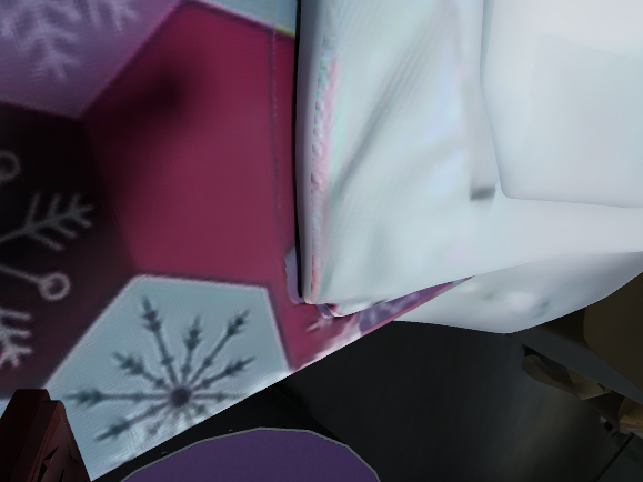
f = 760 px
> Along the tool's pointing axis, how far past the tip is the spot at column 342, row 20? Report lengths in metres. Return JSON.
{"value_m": 0.199}
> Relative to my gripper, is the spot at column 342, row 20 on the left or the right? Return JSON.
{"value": "left"}
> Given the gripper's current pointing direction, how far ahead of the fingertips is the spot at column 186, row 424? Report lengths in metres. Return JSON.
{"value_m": 0.133}
